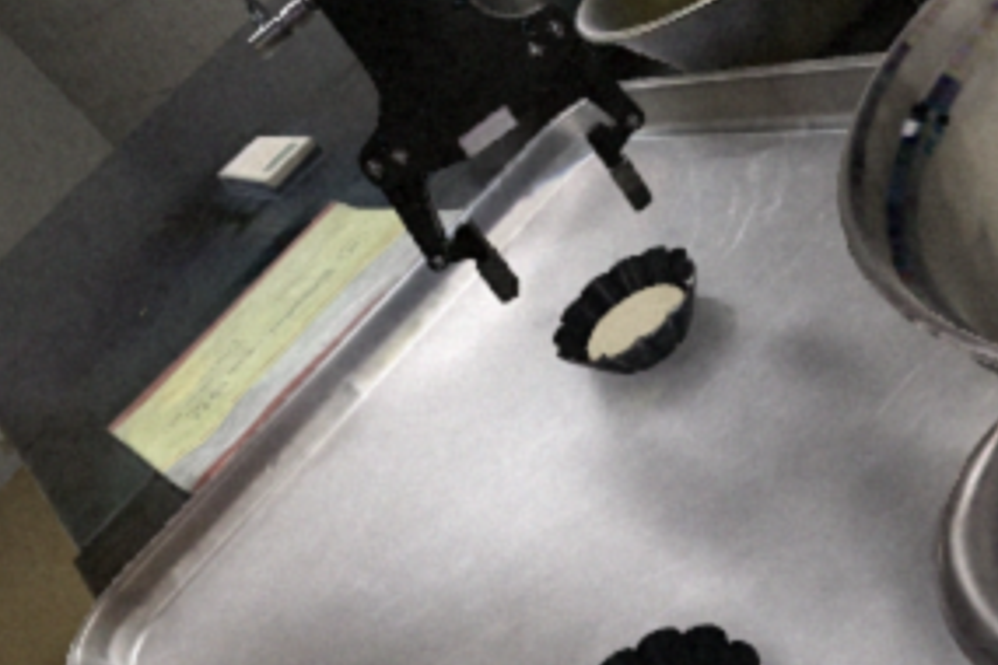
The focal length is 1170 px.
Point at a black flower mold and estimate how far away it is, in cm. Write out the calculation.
Pixel: (656, 274)
Opposite edges: (567, 360), (696, 273)
Size in the image = √((696 − 567)² + (360 − 273)²) = 156 px
Physical size ≈ 6.2 cm
Distance from the camera = focal length × physical size / size in the image = 1170 × 6.2 / 156 = 46.5 cm
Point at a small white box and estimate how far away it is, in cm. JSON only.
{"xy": [253, 166], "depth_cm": 107.3}
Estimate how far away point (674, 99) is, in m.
0.576
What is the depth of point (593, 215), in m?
0.583
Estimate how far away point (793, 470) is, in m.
0.366
